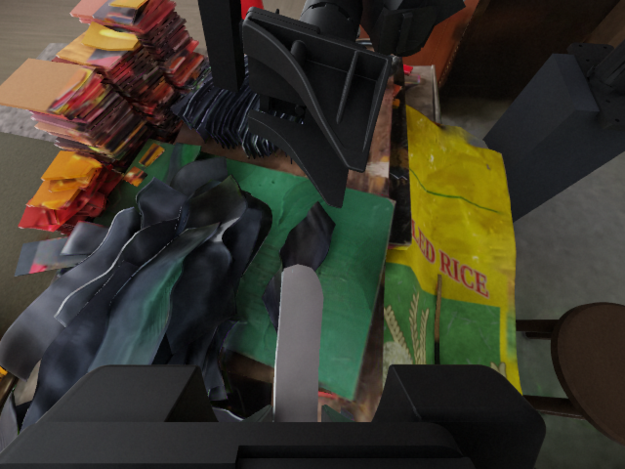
Question: The surface at (x=489, y=244) — depth?
1) 414 millimetres
2) 287 millimetres
3) 199 millimetres
Answer: 1) 414 millimetres

Question: Distance from the black strip at (x=205, y=310) to the surface at (x=324, y=318)?
1) 66 millimetres
2) 117 millimetres
3) 206 millimetres
Answer: 2) 117 millimetres

Question: how far away is the surface at (x=323, y=236) from the surface at (x=419, y=41)
1) 117 millimetres
2) 212 millimetres
3) 35 millimetres
4) 64 millimetres
Answer: 2) 212 millimetres

Question: What's the straight distance from the surface at (x=114, y=185) over to the surface at (x=198, y=131)?
1) 134 millimetres
2) 38 millimetres
3) 20 millimetres
4) 71 millimetres
Answer: 1) 134 millimetres

Question: Tell me the distance between the surface at (x=489, y=244) and the surface at (x=248, y=366).
1) 388 millimetres
2) 226 millimetres
Answer: 1) 388 millimetres

Question: Find the depth of the black strip at (x=205, y=310).
1) 106 millimetres
2) 228 millimetres
Answer: 2) 228 millimetres

